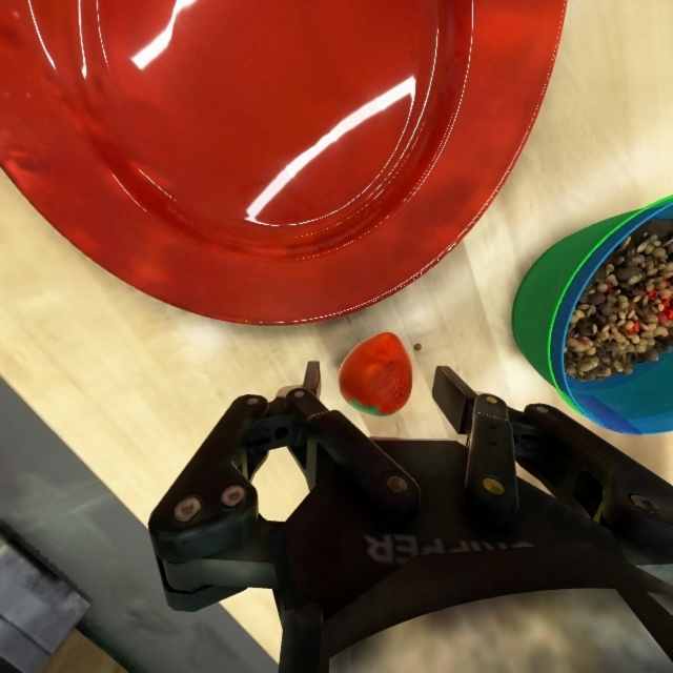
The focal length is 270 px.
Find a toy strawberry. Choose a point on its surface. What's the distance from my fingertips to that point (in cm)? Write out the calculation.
Where the fingertips would meet: at (375, 372), depth ~ 16.9 cm
Toy strawberry: at (365, 387), depth ~ 14.2 cm
Forward = object depth - fingertip depth = 14.2 - 16.9 = -2.7 cm
Right of the fingertips ~ -0.9 cm
Down from the fingertips ~ 0.5 cm
Distance = sqrt(forward**2 + right**2 + down**2) = sqrt((-2.7)**2 + (-0.9)**2 + 0.5**2) = 2.9 cm
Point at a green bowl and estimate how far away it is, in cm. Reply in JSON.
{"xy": [535, 294], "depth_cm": 14.7}
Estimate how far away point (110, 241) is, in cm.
13.4
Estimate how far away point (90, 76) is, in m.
0.128
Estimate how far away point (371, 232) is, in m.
0.144
